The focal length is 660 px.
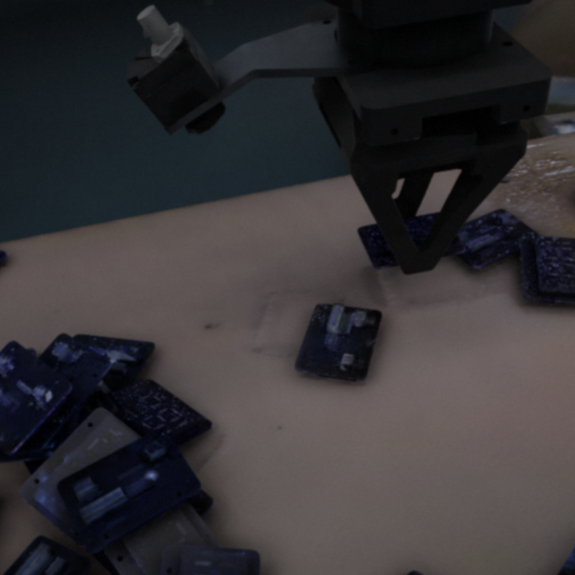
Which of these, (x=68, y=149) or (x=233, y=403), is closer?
(x=233, y=403)

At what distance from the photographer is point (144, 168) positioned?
6.173 ft

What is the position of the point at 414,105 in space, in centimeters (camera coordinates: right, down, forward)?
(4.0, -5.8, 21.3)

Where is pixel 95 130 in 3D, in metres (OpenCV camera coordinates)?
(-0.599, -0.489, 2.083)

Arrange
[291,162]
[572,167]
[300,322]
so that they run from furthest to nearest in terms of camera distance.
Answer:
1. [291,162]
2. [572,167]
3. [300,322]

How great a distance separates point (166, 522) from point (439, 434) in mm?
113

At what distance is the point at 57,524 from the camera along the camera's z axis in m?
0.24

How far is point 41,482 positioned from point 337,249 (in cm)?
19.3

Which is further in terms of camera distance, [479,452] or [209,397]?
[209,397]

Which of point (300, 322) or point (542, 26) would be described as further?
point (542, 26)

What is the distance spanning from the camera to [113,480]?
0.24m

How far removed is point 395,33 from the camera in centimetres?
22.5

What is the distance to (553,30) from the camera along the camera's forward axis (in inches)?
58.91

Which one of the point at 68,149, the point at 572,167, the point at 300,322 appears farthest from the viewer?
the point at 68,149

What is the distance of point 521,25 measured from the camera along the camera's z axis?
1.53 m

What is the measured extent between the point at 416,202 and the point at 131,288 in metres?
0.16

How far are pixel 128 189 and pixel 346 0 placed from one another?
65.32 inches

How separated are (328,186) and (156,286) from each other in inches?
4.98

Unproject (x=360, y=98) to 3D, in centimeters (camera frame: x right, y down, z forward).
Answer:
(2.4, -6.2, 21.8)

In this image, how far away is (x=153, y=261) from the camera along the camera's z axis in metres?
0.37

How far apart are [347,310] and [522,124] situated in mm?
1042

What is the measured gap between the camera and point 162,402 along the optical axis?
28.5 cm

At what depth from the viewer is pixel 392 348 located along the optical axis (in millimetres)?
307
